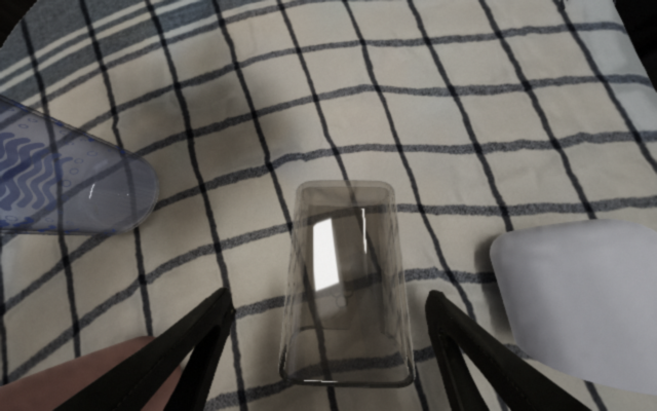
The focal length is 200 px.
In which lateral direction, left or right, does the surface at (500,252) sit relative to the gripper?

right

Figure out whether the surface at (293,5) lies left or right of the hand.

left

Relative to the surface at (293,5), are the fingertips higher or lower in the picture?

lower

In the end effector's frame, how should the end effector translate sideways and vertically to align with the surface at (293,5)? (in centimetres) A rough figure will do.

left by 4; up by 16

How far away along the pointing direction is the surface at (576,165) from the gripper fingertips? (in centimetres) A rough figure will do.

9

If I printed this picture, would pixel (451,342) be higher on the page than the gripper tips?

no

